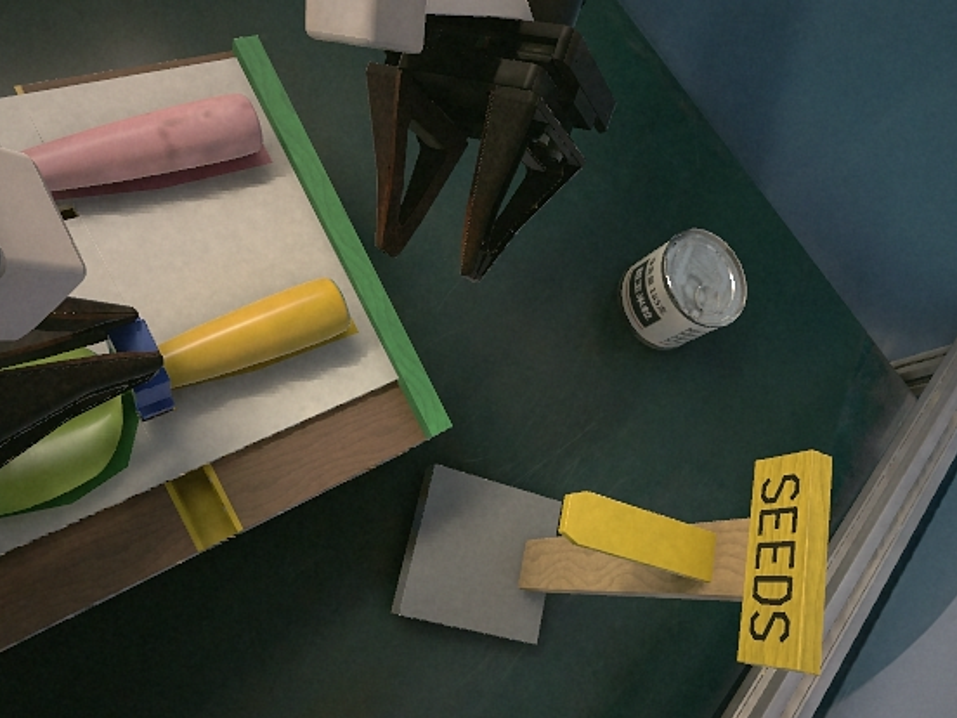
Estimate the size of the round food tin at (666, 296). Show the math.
Actual size ≈ 9.3 cm
Opposite edges: (622, 318), (738, 261)
Size in the image = sqrt((738 - 622)^2 + (318 - 261)^2) = 129 px
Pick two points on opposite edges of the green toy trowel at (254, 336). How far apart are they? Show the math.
Actual size ≈ 2.4 cm
Opposite edges: (244, 307), (263, 360)
Size in the image = sqrt((263 - 244)^2 + (360 - 307)^2) = 56 px
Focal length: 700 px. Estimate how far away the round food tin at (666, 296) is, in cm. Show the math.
Distance from the camera = focal length * actual size / size in the image = 700 * 9.3 / 129 = 50.5 cm
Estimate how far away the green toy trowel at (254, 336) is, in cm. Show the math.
Distance from the camera = focal length * actual size / size in the image = 700 * 2.4 / 56 = 30.0 cm
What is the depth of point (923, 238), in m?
0.620
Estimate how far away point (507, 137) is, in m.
0.284
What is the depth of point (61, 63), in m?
0.397
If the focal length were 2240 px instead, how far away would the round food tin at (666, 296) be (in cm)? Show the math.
Distance from the camera = focal length * actual size / size in the image = 2240 * 9.3 / 129 = 161.5 cm
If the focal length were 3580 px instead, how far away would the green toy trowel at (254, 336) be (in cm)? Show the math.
Distance from the camera = focal length * actual size / size in the image = 3580 * 2.4 / 56 = 153.4 cm
